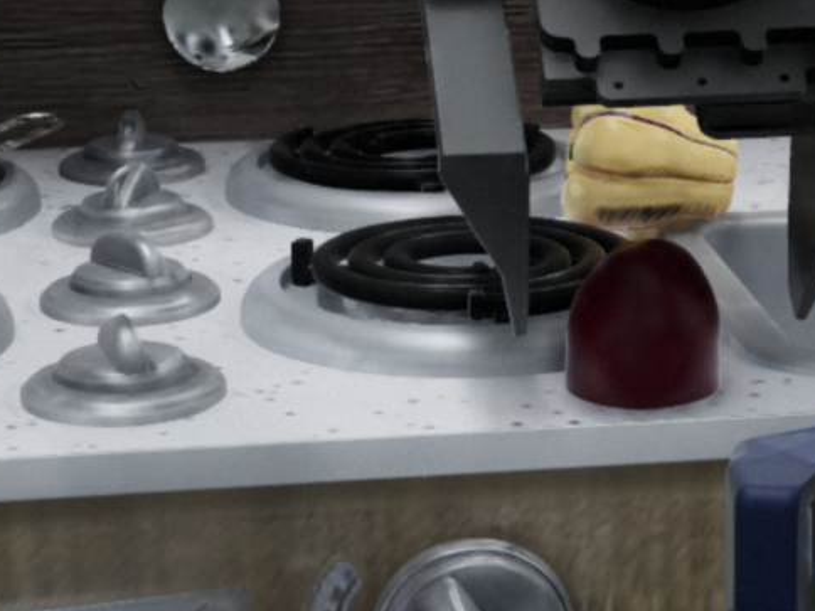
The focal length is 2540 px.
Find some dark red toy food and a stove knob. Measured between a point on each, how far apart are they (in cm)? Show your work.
Dark red toy food: at (628, 361), depth ≈ 66.0 cm
Stove knob: at (88, 366), depth ≈ 66.5 cm
Gap across the image ≈ 14.2 cm
Depth gap = 66.5 − 66.0 = 0.5 cm
Distance = √(gap across the image² + depth gap²) = √(14.2² + 0.5²) = 14.2 cm
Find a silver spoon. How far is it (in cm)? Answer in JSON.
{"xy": [229, 2], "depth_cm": 97.9}
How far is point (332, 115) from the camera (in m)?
1.002
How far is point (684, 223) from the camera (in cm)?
84.6
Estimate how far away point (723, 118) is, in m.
0.608
